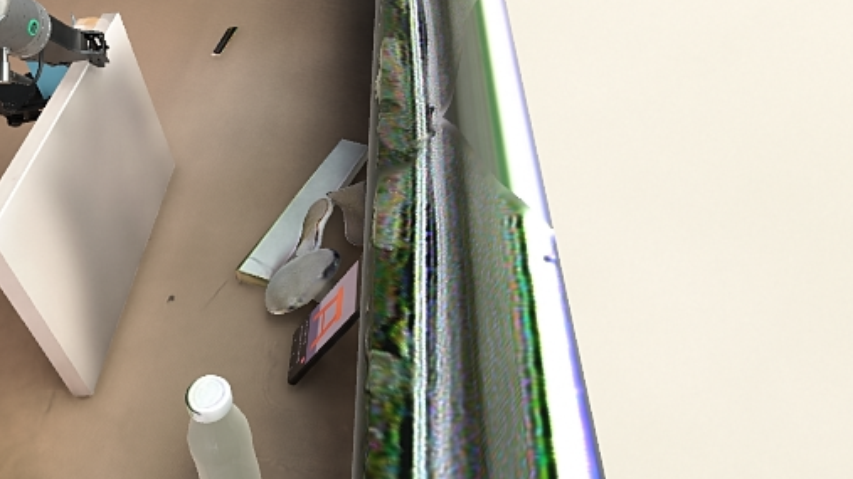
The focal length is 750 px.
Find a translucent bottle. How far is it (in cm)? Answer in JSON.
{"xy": [229, 461], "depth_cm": 63.3}
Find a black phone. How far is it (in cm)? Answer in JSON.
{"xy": [312, 340], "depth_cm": 77.8}
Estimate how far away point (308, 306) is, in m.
0.88
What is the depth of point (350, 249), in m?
0.95
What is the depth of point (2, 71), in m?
0.67
